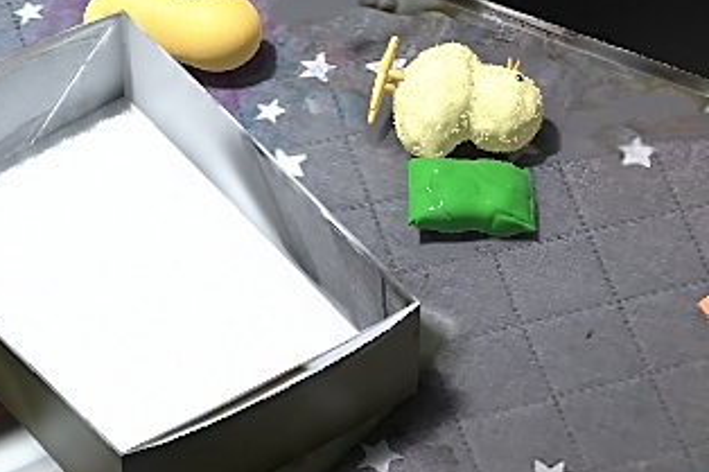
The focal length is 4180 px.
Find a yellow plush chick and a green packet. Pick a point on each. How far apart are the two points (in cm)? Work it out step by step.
Yellow plush chick: at (459, 84), depth ≈ 225.1 cm
Green packet: at (448, 188), depth ≈ 222.6 cm
Offset across the image ≈ 5.6 cm
Depth offset = 225.1 - 222.6 = 2.5 cm
Distance = sqrt(offset across the image^2 + depth offset^2) = sqrt(5.6^2 + 2.5^2) = 6.1 cm
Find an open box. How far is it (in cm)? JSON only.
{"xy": [91, 306], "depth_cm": 220.7}
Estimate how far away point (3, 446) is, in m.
2.145
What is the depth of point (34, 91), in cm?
227.0
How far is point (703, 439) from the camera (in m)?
2.129
